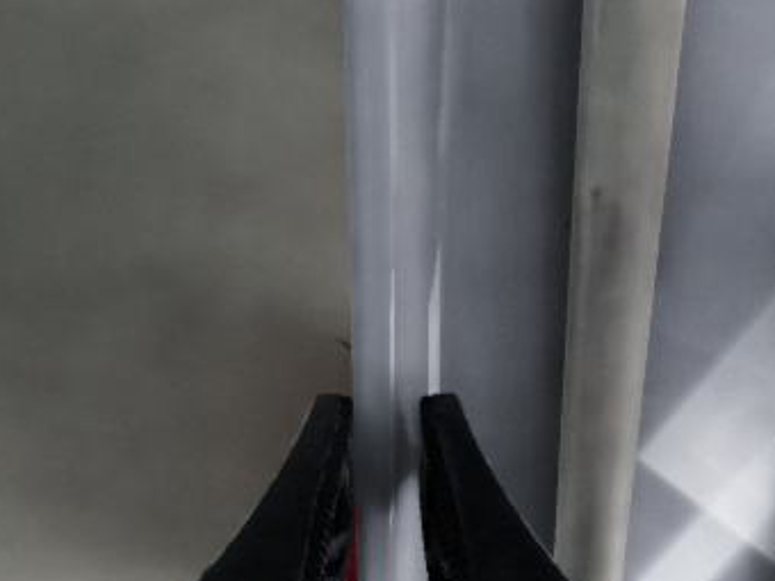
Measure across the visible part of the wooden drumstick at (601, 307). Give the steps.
True size ≈ 1.4 cm
Edges: (568, 305), (651, 312)
Size in pixels = √((651 − 568)² + (312 − 305)²) = 83 px
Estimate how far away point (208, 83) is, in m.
0.202
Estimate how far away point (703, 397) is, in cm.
14.2
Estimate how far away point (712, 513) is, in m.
0.158
